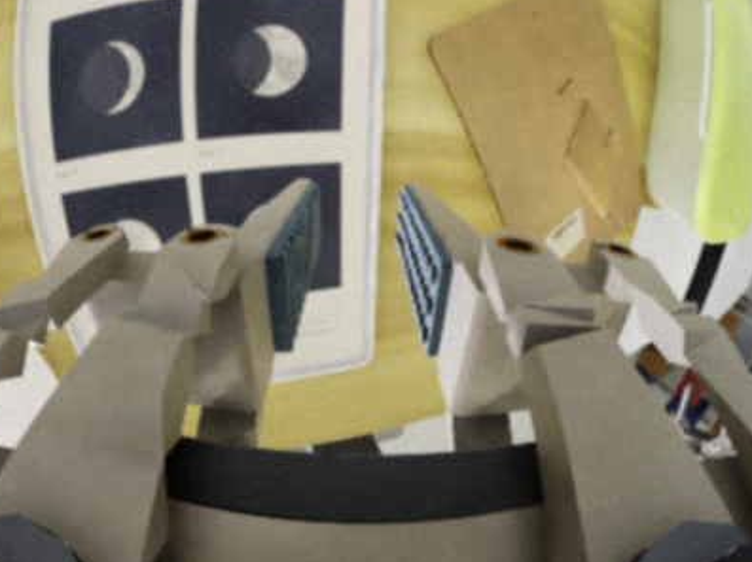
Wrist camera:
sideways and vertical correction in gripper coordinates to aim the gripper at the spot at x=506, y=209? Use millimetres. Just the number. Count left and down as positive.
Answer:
-89, 25
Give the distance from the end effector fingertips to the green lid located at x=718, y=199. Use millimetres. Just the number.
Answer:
332
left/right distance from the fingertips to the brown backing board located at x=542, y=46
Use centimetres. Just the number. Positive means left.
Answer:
-10.9
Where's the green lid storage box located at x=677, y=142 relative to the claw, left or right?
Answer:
right
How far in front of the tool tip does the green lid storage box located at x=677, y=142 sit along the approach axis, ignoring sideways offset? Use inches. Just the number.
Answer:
4.7
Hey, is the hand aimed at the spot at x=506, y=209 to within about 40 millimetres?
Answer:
No
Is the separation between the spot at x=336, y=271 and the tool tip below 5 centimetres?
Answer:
No
